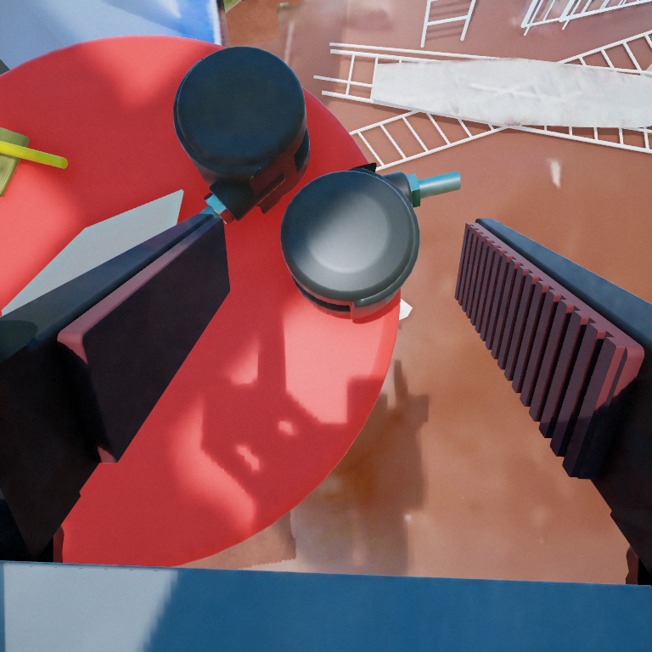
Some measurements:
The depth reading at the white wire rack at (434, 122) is 0.676 m.
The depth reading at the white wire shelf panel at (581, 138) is 0.662 m.
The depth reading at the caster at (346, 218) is 0.150 m.
